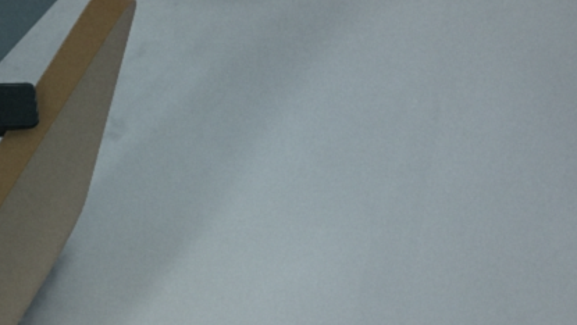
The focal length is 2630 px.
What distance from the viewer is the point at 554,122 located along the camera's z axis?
159.3 cm

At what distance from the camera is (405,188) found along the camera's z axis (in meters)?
1.572

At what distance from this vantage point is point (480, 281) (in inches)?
60.25

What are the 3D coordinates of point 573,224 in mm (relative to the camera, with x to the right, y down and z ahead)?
(168, 36, 1549)

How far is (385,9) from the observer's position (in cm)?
165.2

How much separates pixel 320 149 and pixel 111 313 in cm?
16.7

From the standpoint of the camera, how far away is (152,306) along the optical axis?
153.5cm

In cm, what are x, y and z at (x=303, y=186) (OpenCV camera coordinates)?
(0.9, 1.5, 157.8)

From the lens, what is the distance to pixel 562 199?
156.0 centimetres

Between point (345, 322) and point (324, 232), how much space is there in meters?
0.065

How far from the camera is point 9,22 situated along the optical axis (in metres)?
2.628

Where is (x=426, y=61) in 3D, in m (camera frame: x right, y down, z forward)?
(0.085, -0.062, 1.626)

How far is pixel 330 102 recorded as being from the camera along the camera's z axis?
5.292 ft

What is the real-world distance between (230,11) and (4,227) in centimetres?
42.6

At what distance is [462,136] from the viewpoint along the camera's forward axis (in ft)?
5.221

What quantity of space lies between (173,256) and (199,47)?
6.16 inches

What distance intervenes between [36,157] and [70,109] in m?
0.036
